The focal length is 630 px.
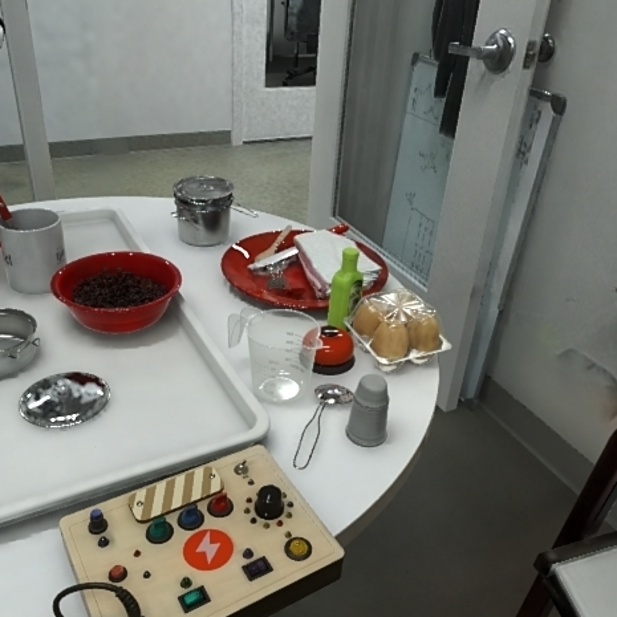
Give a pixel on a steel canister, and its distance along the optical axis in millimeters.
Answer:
[197,231], 1036 millimeters

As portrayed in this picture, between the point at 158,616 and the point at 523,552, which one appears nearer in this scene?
the point at 158,616

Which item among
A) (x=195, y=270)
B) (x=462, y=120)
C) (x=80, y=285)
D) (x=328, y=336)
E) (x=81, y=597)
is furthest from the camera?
(x=462, y=120)

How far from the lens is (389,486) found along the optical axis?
0.62 m

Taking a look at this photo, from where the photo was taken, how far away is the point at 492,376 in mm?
1853

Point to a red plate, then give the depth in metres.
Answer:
(296, 275), 0.982 metres

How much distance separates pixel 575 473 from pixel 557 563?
2.634 ft

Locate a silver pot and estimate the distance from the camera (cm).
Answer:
[5,345], 77.1 cm

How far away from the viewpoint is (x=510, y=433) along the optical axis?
5.944 ft

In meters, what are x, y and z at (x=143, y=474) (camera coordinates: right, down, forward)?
(-0.151, 0.152, 0.579)

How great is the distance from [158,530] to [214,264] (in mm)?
551

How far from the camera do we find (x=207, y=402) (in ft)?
2.33

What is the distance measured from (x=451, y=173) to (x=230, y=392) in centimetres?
112.0

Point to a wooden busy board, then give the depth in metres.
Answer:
(232, 520), 0.540 metres

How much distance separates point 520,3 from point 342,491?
1.18 meters

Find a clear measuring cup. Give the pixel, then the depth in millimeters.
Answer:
[293, 333], 746 millimeters

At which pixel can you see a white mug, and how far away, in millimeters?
[28,264], 854 millimeters

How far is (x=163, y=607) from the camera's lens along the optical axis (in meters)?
0.47

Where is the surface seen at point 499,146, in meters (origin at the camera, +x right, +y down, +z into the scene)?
(0.445, -0.377, 1.470)

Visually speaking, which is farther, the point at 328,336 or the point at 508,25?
the point at 508,25

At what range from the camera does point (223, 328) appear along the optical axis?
848 millimetres

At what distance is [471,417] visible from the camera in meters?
1.86

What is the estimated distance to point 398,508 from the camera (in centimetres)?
154.6
